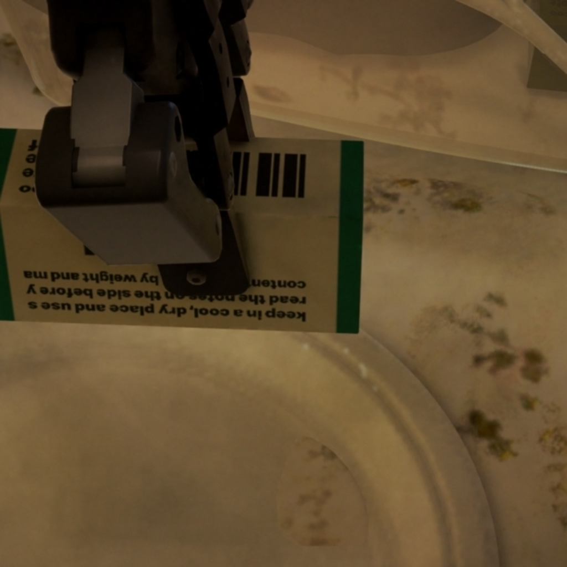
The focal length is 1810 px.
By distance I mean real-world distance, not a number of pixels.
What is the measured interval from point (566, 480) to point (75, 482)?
0.553 ft

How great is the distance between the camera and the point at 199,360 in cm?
64.6

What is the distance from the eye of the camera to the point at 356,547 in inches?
23.64

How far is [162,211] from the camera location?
0.370 m

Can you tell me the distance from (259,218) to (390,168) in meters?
0.281

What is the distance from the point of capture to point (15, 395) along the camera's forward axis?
2.088 ft

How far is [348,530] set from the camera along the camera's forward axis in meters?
0.604

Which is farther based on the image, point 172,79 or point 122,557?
point 122,557

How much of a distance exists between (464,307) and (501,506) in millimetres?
86

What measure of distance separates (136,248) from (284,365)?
9.51 inches

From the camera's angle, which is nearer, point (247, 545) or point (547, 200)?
point (247, 545)

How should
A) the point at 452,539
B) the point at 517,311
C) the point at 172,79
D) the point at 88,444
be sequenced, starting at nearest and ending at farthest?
the point at 172,79, the point at 452,539, the point at 88,444, the point at 517,311

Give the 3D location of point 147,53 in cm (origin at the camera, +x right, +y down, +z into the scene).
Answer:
(-2.8, -4.7, 36.8)

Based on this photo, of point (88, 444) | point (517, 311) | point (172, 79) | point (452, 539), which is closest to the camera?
point (172, 79)

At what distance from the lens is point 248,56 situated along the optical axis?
453 millimetres

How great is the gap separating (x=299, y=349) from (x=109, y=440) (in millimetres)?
73

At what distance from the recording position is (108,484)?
2.013 ft

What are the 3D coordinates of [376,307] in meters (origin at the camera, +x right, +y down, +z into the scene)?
(0.034, 0.009, 0.670)

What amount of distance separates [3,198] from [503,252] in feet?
0.918

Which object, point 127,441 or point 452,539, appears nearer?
point 452,539

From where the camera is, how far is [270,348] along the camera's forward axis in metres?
0.638

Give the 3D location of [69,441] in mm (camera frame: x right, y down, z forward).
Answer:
(-74, 54, 624)

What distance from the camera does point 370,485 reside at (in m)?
0.613
